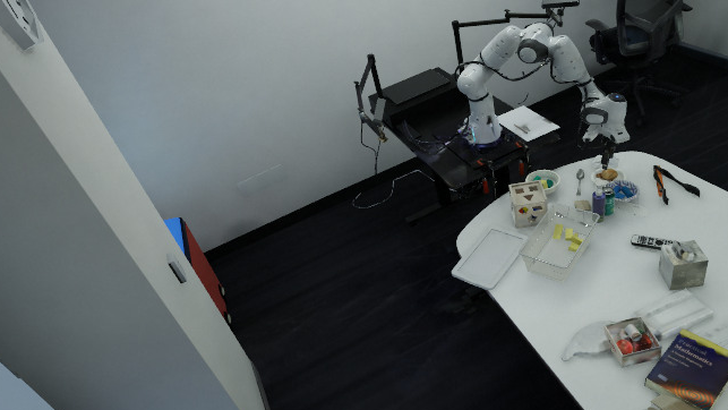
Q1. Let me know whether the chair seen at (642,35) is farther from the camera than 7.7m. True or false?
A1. False

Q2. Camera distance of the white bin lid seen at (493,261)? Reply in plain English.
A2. It's about 2.22m away.

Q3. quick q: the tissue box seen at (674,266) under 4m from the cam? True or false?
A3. True

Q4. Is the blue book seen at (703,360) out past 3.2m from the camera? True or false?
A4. False

